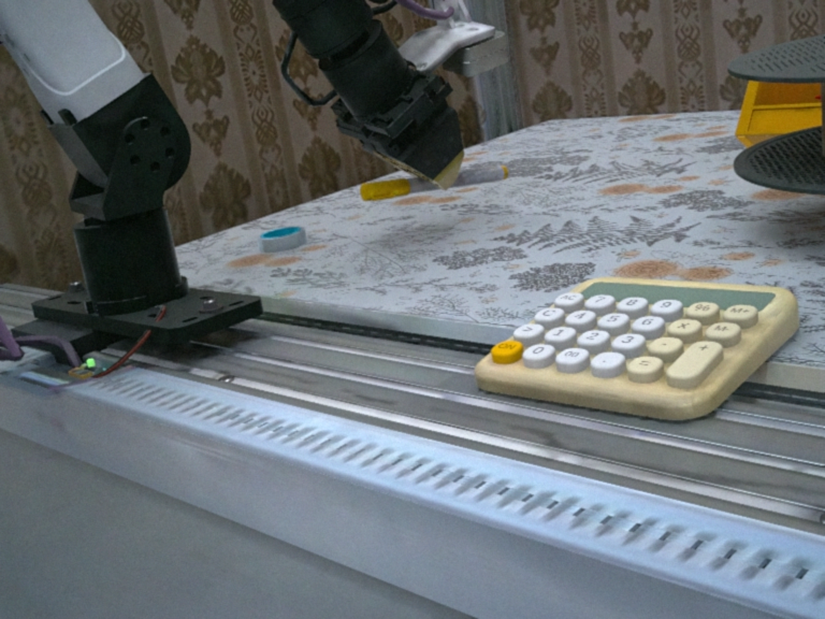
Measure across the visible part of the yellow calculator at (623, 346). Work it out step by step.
Actual size ≈ 12.4 cm
Edges: (507, 340), (769, 355)
Size in the image = √((769 − 507)² + (355 − 340)²) = 262 px
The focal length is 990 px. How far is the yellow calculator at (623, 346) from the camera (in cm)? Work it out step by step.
Depth = focal length × actual size / size in the image = 990 × 12.4 / 262 = 46.9 cm
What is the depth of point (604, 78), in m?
1.291
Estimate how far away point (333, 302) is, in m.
0.683
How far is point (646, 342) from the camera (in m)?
0.476
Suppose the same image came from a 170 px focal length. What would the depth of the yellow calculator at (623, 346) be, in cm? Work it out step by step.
Depth = focal length × actual size / size in the image = 170 × 12.4 / 262 = 8.0 cm
